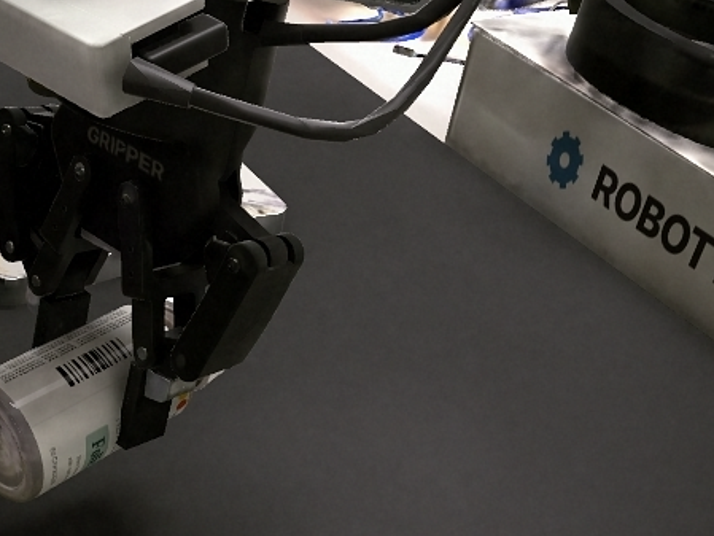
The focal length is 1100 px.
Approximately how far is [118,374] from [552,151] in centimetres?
47.1

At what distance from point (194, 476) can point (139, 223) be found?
183 mm

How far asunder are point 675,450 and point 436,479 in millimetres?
141

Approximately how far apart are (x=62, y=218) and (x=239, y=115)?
16.2 cm

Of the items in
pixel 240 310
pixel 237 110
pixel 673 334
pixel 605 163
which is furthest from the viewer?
pixel 605 163

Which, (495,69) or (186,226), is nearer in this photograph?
(186,226)

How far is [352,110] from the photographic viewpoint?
0.887 meters

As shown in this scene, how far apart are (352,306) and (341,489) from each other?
155 millimetres

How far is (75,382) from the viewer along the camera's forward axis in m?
0.394

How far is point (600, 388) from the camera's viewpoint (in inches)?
25.01

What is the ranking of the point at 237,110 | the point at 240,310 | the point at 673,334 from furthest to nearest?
the point at 673,334
the point at 240,310
the point at 237,110

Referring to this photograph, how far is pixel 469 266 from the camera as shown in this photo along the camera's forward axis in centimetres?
72.1

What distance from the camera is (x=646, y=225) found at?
744 millimetres

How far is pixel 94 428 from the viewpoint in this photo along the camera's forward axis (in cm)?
39.6

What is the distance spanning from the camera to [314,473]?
533 millimetres

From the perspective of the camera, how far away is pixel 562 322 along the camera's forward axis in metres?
0.686

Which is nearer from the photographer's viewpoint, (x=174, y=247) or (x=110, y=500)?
(x=174, y=247)

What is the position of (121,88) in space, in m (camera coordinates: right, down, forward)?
(-0.057, -0.044, 0.264)

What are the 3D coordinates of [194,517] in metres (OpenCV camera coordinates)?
(-0.074, 0.113, 0.493)

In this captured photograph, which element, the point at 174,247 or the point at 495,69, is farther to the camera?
the point at 495,69

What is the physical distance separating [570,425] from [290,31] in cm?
33.5

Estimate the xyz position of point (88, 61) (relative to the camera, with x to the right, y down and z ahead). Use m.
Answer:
(-0.063, -0.049, 0.256)

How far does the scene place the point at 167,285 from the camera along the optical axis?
387mm
